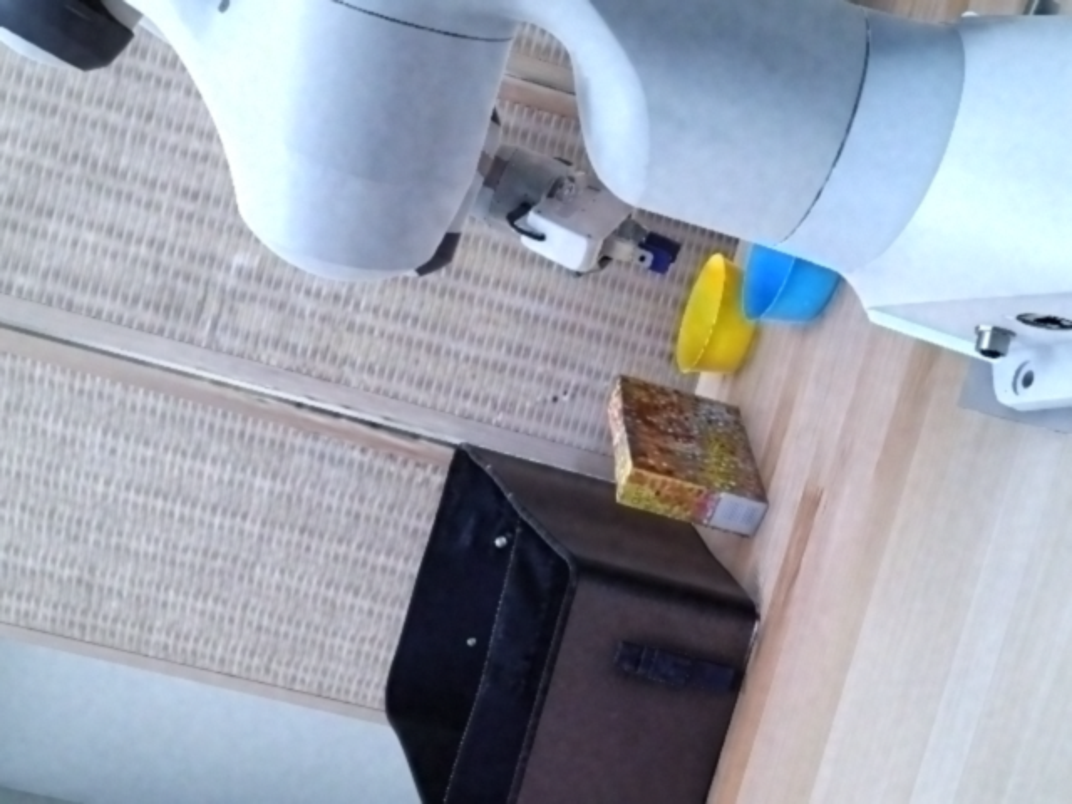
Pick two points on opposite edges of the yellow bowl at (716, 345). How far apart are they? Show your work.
Physical size ≈ 10.1 cm
Edge pixels: (704, 371), (739, 266)
Size in pixels = sqrt((739 - 704)^2 + (371 - 266)^2) = 111 px
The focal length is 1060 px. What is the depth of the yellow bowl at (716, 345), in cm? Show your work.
Depth = focal length * physical size / size in pixels = 1060 * 10.1 / 111 = 96.5 cm
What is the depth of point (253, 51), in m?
0.433
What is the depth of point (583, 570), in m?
0.759
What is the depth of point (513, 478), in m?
0.972
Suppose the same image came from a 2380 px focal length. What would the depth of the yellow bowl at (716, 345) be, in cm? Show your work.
Depth = focal length * physical size / size in pixels = 2380 * 10.1 / 111 = 216.6 cm
